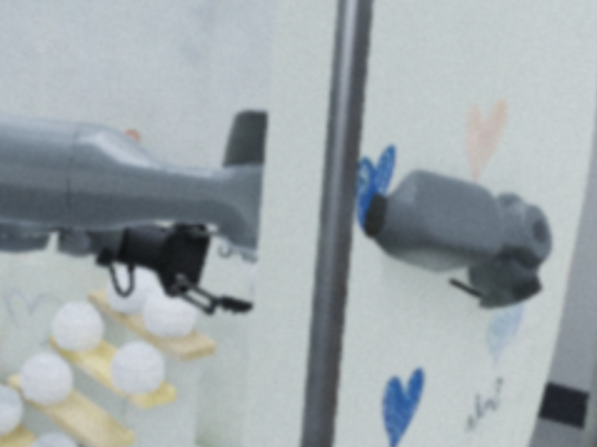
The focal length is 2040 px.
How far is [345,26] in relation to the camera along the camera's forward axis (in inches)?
56.11

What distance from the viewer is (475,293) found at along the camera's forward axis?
74.22 inches

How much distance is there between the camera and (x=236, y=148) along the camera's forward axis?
5.322 ft

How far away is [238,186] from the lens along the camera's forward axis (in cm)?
160.5

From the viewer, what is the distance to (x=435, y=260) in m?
1.801

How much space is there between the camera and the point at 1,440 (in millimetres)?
2340

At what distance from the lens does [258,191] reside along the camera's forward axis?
1.602 m
